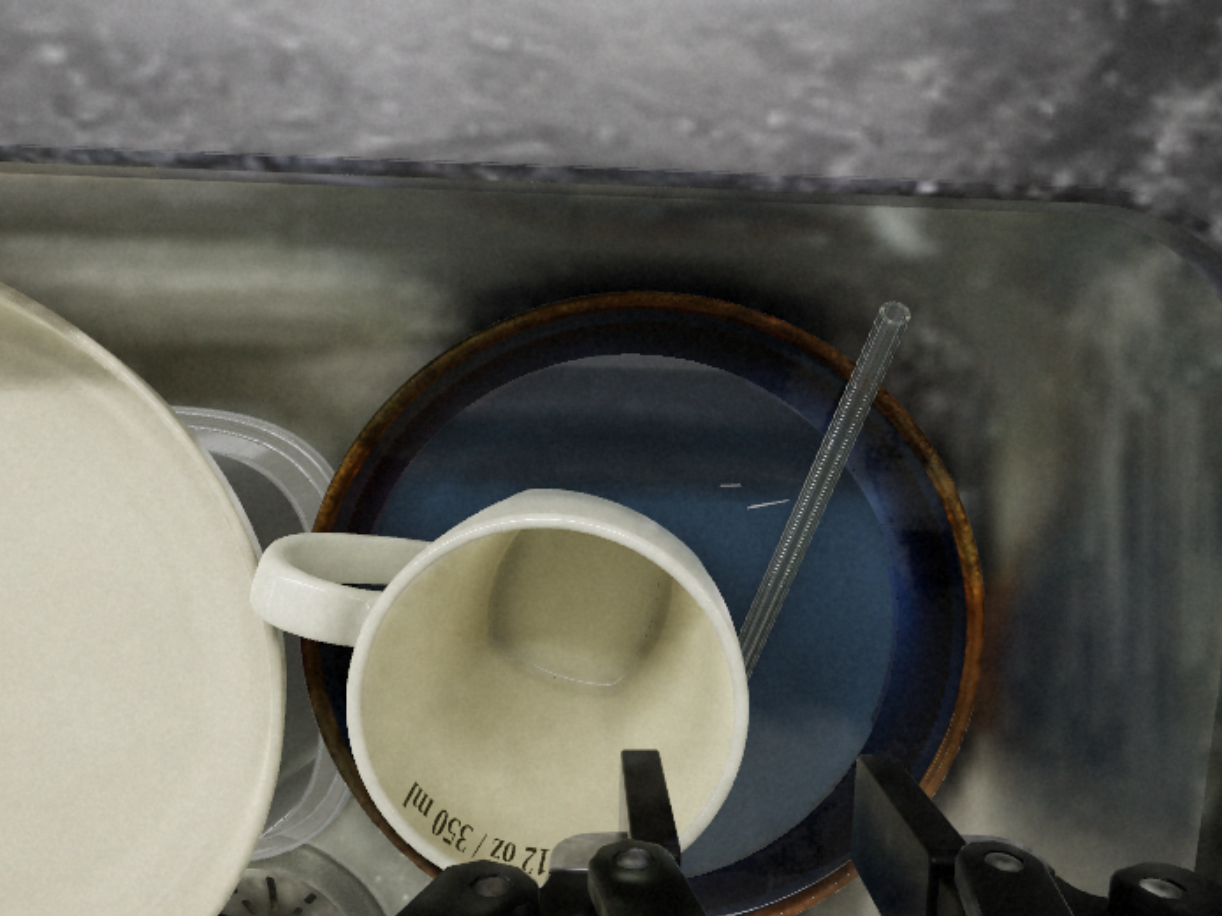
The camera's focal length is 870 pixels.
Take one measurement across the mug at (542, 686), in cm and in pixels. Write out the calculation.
True span ≈ 9.2 cm
Opposite edges: (347, 724), (740, 649)
Span in pixels = √((740 − 347)² + (724 − 649)²) = 400 px
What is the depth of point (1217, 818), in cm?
17.9
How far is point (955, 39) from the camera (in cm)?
15.1
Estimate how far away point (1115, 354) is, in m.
0.22
